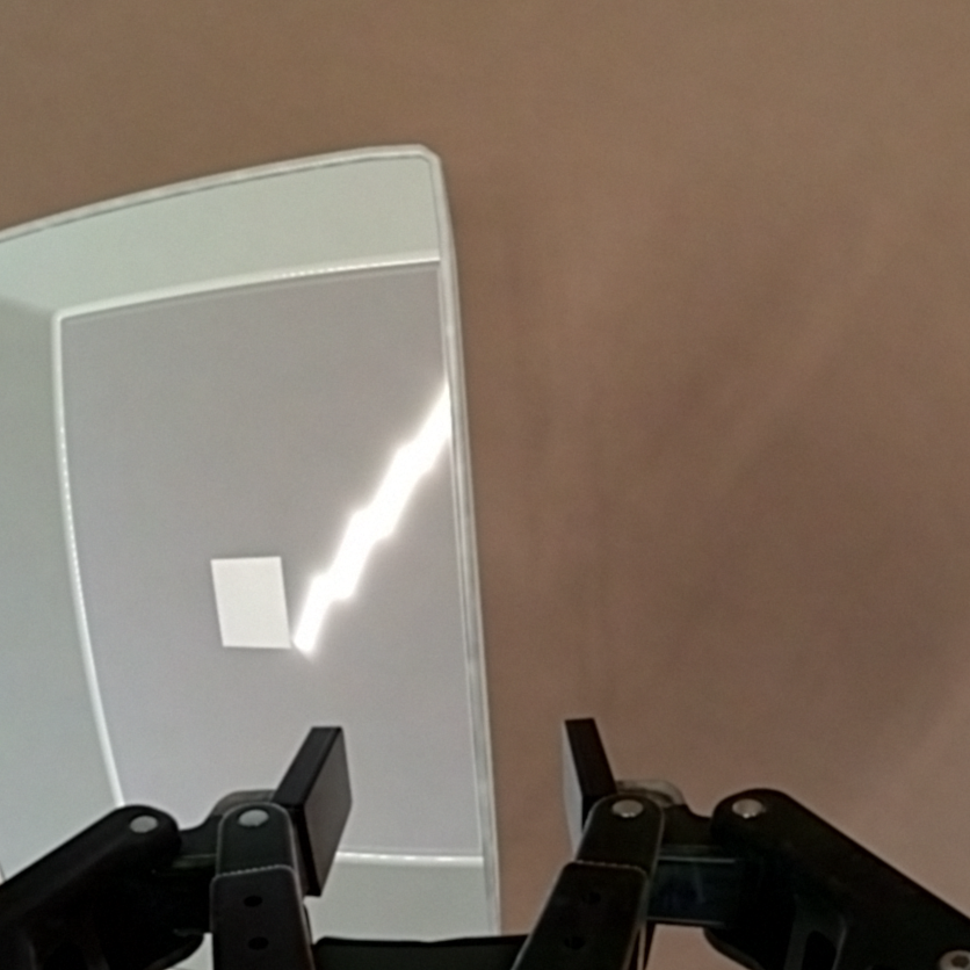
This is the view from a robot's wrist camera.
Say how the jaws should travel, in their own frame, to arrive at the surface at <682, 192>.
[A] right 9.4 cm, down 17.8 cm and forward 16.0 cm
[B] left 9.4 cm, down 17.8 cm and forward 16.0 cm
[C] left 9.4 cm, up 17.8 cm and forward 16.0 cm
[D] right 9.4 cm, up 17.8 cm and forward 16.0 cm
D
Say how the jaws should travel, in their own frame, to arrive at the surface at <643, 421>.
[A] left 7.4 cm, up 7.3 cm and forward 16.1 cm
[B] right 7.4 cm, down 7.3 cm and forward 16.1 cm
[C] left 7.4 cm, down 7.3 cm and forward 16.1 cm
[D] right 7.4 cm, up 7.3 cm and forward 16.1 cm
D
